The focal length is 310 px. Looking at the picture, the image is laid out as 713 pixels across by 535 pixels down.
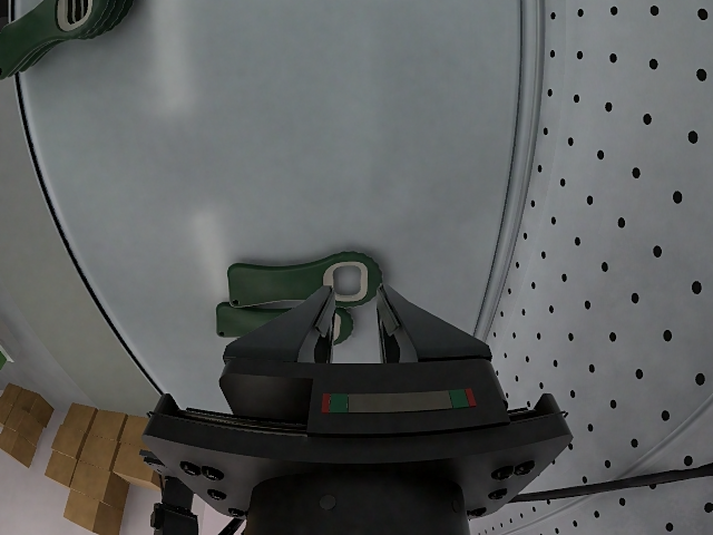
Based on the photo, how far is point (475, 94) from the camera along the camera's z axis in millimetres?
143

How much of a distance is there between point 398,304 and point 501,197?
119 millimetres

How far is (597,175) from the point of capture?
0.12m

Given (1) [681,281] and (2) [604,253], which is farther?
(2) [604,253]

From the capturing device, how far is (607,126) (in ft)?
0.33

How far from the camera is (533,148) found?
167 mm

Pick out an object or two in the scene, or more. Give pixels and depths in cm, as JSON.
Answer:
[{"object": "green bottle opener", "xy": [257, 278], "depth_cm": 19.5}]

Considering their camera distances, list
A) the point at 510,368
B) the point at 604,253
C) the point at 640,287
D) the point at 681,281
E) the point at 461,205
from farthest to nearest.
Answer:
the point at 510,368, the point at 461,205, the point at 604,253, the point at 640,287, the point at 681,281

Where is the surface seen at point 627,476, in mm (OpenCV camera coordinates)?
(131, 101, 83)

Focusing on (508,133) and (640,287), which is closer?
(640,287)

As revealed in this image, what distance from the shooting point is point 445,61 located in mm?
133

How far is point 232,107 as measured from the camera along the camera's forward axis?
0.457 feet

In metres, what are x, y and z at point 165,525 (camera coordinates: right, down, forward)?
(-0.331, 0.446, 0.328)

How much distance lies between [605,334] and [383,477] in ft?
0.46

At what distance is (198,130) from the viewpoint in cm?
14.4

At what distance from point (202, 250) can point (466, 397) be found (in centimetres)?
18.3

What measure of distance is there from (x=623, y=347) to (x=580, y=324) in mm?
34

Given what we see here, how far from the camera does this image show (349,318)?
0.22 m
